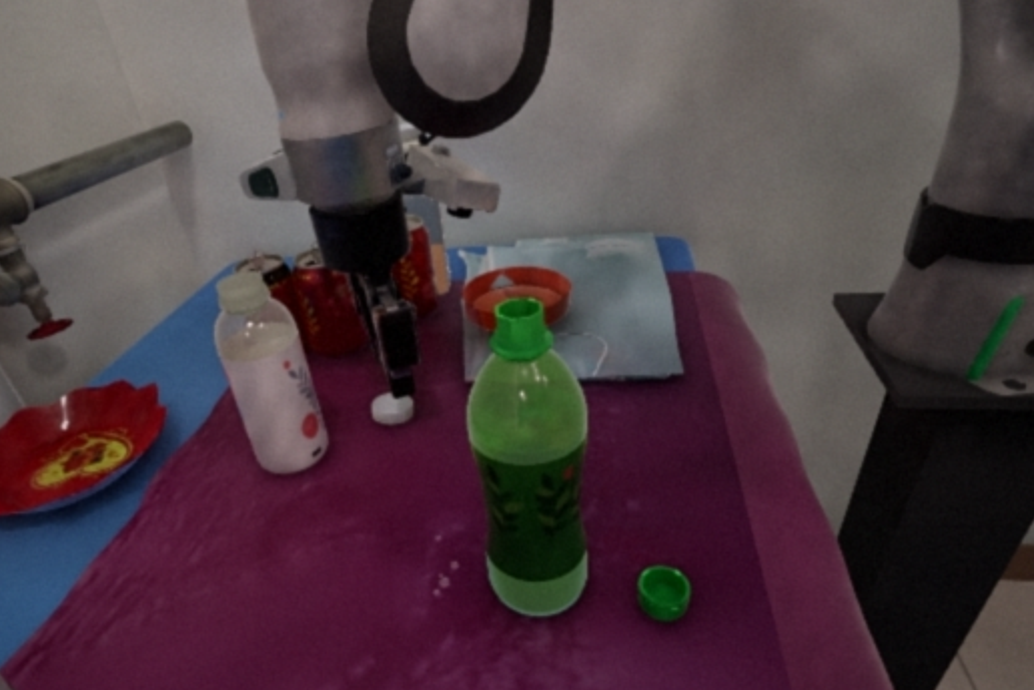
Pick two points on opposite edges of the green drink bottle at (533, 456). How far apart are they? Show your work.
Physical span ≈ 6.0 cm
Opposite edges: (473, 456), (585, 456)
Span in the image = 585 - 473 = 112 px
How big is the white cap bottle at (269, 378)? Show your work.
Physical span ≈ 17.3 cm
Opposite edges: (234, 272), (300, 469)
Span in the image = √((300 - 234)² + (469 - 272)²) = 208 px
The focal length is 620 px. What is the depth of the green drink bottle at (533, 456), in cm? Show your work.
Distance = focal length · physical span / span in the image = 620 · 6.0 / 112 = 33.2 cm
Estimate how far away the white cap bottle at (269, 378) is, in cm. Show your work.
Distance = focal length · physical span / span in the image = 620 · 17.3 / 208 = 51.6 cm
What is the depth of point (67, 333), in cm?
81.2
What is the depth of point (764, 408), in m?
0.547
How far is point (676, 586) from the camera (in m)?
0.391
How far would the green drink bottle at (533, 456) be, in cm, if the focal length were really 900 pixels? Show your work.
Distance = focal length · physical span / span in the image = 900 · 6.0 / 112 = 48.2 cm
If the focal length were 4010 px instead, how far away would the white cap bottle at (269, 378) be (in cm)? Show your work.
Distance = focal length · physical span / span in the image = 4010 · 17.3 / 208 = 333.5 cm
